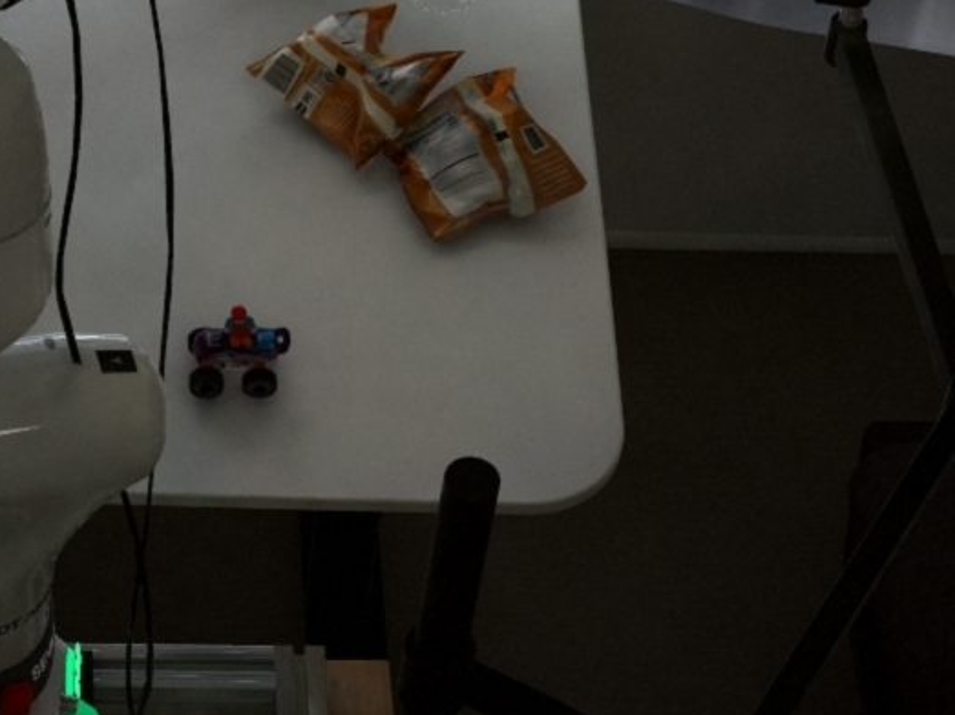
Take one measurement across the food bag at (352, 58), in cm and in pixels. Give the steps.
Real span ≈ 11.6 cm
Opposite edges: (316, 24), (414, 116)
Span in pixels = sqrt((414 - 316)^2 + (116 - 24)^2) = 134 px
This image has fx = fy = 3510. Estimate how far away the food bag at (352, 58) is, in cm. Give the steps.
Depth = focal length * real span / span in pixels = 3510 * 11.6 / 134 = 303.9 cm
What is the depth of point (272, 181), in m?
2.850
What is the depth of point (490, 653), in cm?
345.7
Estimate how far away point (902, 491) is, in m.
2.143
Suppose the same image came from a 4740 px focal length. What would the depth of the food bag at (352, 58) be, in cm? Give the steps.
Depth = focal length * real span / span in pixels = 4740 * 11.6 / 134 = 410.3 cm
